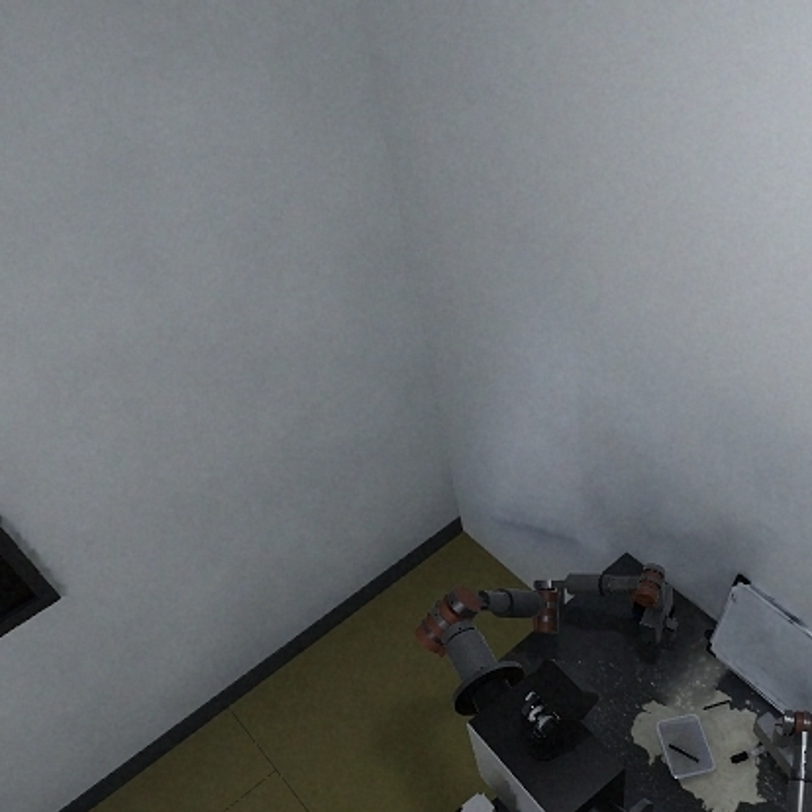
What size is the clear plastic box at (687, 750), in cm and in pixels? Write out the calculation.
Actual size ~ 15.1 cm
Opposite edges: (676, 718), (695, 774)
Apparent size = sqrt((695 - 676)**2 + (774 - 718)**2) = 59 px
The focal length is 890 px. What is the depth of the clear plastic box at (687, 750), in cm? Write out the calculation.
Distance = focal length * actual size / apparent size = 890 * 15.1 / 59 = 227.8 cm
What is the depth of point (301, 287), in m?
2.595
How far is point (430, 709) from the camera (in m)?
3.361
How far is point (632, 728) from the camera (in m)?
2.444
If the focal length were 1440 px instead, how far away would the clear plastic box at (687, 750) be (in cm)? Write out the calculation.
Distance = focal length * actual size / apparent size = 1440 * 15.1 / 59 = 368.5 cm
